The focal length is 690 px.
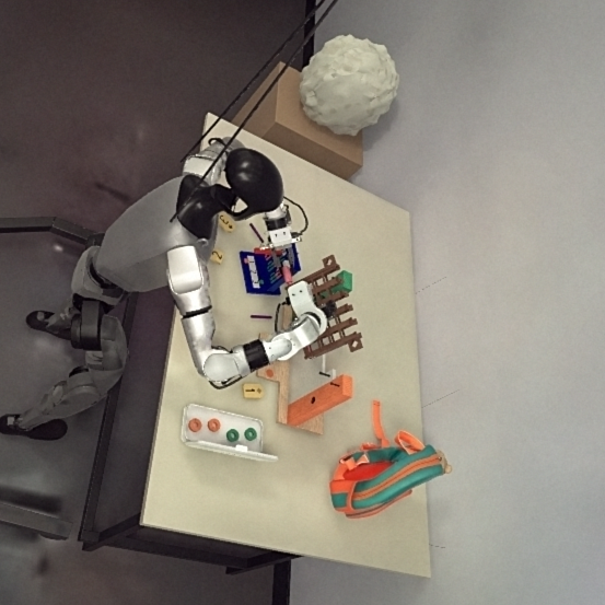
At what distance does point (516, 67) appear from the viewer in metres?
2.19

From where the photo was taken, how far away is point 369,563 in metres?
1.72

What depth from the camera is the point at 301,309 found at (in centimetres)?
152.3

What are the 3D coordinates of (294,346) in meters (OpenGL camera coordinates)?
(-0.016, -0.091, -1.445)

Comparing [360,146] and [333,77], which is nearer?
[333,77]

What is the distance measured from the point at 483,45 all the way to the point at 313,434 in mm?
1496

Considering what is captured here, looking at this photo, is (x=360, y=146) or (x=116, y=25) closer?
(x=360, y=146)

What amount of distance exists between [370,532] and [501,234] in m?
0.91

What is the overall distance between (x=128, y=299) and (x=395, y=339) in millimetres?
929

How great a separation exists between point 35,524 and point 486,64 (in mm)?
2013

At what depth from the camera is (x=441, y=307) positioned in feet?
6.98

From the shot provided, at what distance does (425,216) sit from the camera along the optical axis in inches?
92.79

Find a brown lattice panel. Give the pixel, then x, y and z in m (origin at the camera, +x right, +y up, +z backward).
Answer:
(345, 307), at (0.098, -0.012, -1.595)

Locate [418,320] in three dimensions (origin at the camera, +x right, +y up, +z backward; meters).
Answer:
(0.367, -0.055, -2.205)

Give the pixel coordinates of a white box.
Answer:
(202, 439)

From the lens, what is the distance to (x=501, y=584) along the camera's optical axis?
1.63m

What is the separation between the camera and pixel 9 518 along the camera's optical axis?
1.91 meters

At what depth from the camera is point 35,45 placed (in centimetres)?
277.9

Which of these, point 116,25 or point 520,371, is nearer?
point 520,371
